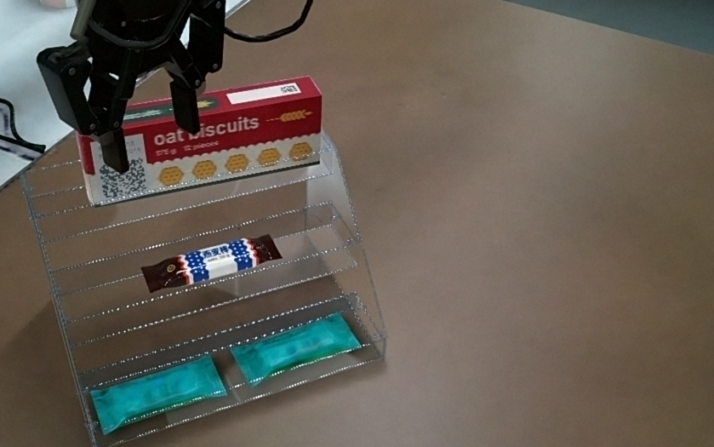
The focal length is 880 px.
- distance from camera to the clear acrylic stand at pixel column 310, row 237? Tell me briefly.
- 96.1 centimeters.
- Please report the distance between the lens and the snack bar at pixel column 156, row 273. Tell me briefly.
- Its depth is about 89.1 centimeters.
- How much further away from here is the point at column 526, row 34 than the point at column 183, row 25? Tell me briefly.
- 86.2 centimeters, approximately.
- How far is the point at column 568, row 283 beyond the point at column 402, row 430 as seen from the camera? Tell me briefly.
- Just about 16.6 centimeters.
